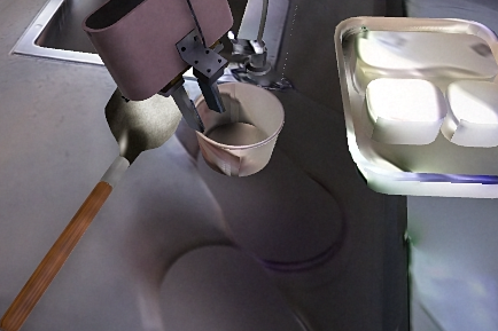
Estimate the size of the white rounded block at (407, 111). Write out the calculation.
True size ≈ 7.8 cm
Endpoints: (361, 111), (447, 111)
Size in pixels = 447 - 361 = 86 px
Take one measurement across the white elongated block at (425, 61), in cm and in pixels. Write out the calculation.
True size ≈ 14.7 cm
Endpoints: (349, 63), (495, 61)
Size in pixels = √((495 - 349)² + (63 - 61)²) = 146 px
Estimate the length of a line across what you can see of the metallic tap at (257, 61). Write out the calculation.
True size ≈ 4.8 cm
Endpoints: (257, 42), (257, 75)
Size in pixels = 75 - 42 = 33 px
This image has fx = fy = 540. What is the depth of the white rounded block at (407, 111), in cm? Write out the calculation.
Distance = focal length · true size / size in pixels = 540 · 7.8 / 86 = 49.0 cm
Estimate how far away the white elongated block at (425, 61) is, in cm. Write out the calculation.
Distance = focal length · true size / size in pixels = 540 · 14.7 / 146 = 54.4 cm
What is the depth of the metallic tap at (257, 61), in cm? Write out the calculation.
Distance = focal length · true size / size in pixels = 540 · 4.8 / 33 = 78.5 cm
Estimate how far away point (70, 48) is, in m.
0.960
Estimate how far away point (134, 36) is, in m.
0.471
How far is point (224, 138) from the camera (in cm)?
70.3
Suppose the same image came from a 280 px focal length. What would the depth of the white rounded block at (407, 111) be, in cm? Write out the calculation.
Distance = focal length · true size / size in pixels = 280 · 7.8 / 86 = 25.4 cm
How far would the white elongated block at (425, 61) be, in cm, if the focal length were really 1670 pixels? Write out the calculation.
Distance = focal length · true size / size in pixels = 1670 · 14.7 / 146 = 168.1 cm
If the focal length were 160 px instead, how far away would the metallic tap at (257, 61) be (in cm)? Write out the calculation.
Distance = focal length · true size / size in pixels = 160 · 4.8 / 33 = 23.3 cm
